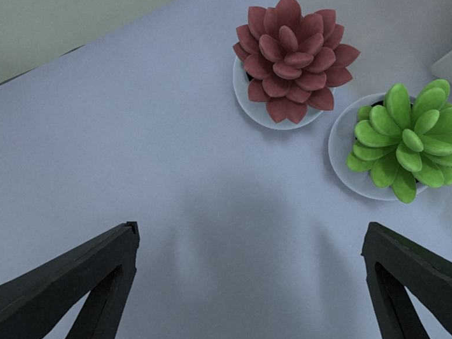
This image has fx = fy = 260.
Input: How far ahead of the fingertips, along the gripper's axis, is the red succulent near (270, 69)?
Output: about 6.7 cm
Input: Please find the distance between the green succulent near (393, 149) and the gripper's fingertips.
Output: about 8.9 cm
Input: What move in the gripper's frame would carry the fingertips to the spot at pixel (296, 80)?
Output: right 2.3 cm; up 4.3 cm; forward 6.3 cm
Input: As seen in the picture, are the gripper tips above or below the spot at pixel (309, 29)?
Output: below
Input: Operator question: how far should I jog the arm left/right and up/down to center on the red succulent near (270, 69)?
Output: right 1.0 cm; up 4.8 cm
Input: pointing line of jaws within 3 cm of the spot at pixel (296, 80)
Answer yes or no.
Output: no
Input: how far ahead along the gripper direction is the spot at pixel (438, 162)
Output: about 2.7 cm
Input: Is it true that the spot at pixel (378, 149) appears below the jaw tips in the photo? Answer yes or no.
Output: no
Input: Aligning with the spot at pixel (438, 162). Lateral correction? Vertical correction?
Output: right 8.3 cm; up 1.4 cm
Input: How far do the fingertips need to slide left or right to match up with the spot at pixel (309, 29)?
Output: right 2.7 cm
